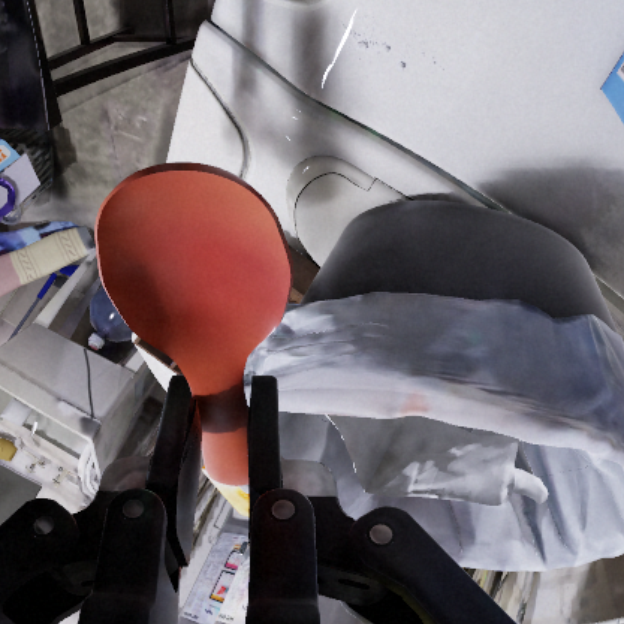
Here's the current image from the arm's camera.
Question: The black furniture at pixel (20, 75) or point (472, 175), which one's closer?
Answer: Point (472, 175).

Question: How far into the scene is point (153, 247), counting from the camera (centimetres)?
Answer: About 7.8 centimetres.

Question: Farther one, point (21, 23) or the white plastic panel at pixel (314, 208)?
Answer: Point (21, 23).

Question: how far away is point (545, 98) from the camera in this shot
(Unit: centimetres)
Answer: About 33.6 centimetres.

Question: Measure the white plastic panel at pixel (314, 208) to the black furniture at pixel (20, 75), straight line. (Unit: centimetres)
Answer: About 71.7 centimetres.

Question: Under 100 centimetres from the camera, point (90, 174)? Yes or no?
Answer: No.

